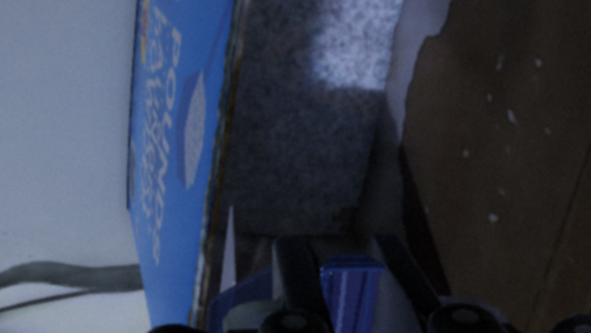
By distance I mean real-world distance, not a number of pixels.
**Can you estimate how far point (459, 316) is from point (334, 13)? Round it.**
35 cm

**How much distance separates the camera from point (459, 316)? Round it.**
13 cm

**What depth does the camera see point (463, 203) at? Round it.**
39 cm

